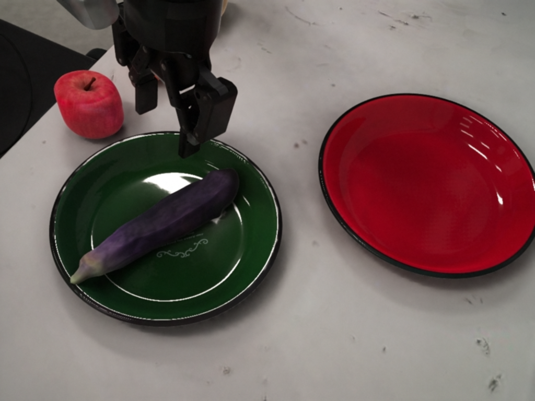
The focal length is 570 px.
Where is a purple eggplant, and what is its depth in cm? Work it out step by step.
Pixel: (140, 238)
Opposite edges: (74, 273), (239, 180)
Size in the image = √((239 − 74)² + (273 − 180)²) = 189 px
True size ≈ 18.7 cm
Depth = focal length × true size ÷ size in the image = 570 × 18.7 ÷ 189 = 56.4 cm
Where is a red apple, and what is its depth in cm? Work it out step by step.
Pixel: (82, 111)
Opposite edges: (79, 70), (101, 138)
Size in the image = √((101 − 79)² + (138 − 70)²) = 71 px
True size ≈ 7.6 cm
Depth = focal length × true size ÷ size in the image = 570 × 7.6 ÷ 71 = 61.0 cm
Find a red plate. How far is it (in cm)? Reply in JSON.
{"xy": [408, 206], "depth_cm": 63.1}
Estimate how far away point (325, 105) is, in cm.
70.9
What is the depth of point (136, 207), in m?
0.597
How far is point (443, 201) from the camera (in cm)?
63.9
